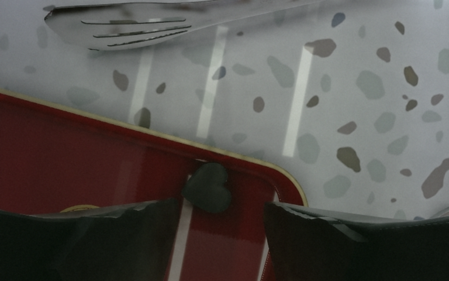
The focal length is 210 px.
Is the spot at pixel (401, 35) beyond where the jaws end up after a 4 cm advance along their pointing direction? Answer: Yes.
Is the dark chocolate beyond where the jaws end up after a 3 cm advance along their pointing direction? Answer: No.
Is the spot at pixel (351, 54) beyond where the jaws end up after a 10 cm advance along their pointing direction? Answer: No.
Is the spot at pixel (205, 239) beyond where the jaws end up after a 2.8 cm advance along their pointing direction? Answer: No.
How far left/right must the TCP travel to sit in line with the spot at pixel (205, 239), in cm? No need to be exact. Digits only. Use signs: + is right. Answer: -1
What is the up/down distance the TCP must travel in the tool frame to align with the spot at pixel (351, 54), in cm? No need to be exact. Digits only. Positive means up. Answer: 5
